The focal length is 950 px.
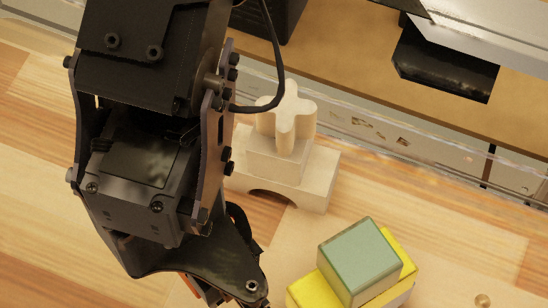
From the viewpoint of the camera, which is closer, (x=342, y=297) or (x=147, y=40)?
(x=147, y=40)

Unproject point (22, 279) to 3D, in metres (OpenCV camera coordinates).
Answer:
(-0.139, 0.070, 0.522)

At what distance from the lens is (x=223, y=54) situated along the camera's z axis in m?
0.282

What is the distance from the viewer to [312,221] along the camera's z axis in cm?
53.6

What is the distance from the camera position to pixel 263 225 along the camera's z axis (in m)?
0.535

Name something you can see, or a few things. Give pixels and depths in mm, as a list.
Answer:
- green cube [345, 265]: 433 mm
- natural wood cube [268, 165]: 500 mm

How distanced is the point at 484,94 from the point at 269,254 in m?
0.177

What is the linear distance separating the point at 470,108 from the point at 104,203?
728mm

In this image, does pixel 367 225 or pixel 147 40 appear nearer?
pixel 147 40

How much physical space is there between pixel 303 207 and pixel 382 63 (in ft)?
1.639

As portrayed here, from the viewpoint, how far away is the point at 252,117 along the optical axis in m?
0.565

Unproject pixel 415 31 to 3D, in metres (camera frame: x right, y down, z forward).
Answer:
(0.092, -0.080, 0.613)

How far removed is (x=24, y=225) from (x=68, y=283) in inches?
1.74

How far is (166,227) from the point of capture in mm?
306

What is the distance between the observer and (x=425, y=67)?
0.601m

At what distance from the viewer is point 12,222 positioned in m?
0.537

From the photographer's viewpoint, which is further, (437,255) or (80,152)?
(437,255)

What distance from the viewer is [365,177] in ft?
1.795
